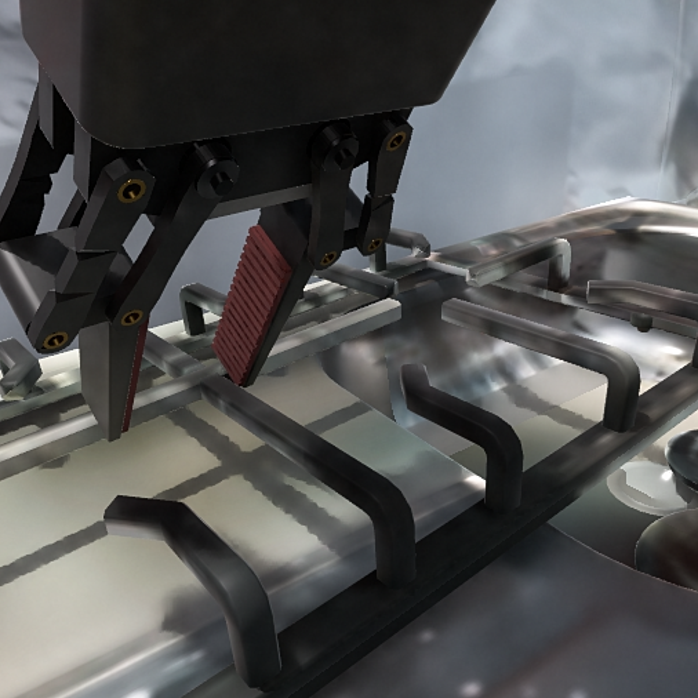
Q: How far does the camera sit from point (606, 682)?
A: It's roughly 181 mm from the lens.
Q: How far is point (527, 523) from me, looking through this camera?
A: Maybe 229 mm.
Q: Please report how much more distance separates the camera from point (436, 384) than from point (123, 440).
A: The gap is 203 mm.
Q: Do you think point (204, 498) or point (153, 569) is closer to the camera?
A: Point (153, 569) is closest.
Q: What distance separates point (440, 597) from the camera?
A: Close to 207 mm.
